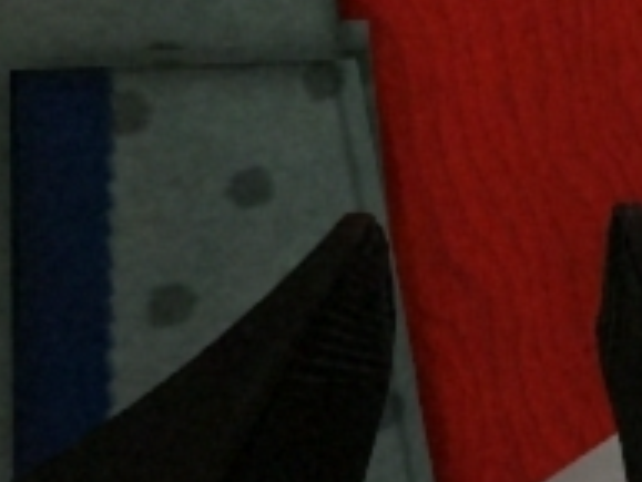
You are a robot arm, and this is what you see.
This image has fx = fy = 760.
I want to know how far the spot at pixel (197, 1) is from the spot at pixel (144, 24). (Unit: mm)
10
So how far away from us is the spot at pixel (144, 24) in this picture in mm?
150
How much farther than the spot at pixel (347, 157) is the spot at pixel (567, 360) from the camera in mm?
33
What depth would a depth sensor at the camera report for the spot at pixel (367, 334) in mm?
97
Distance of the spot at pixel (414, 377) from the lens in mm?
175
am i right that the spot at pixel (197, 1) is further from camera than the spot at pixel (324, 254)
yep
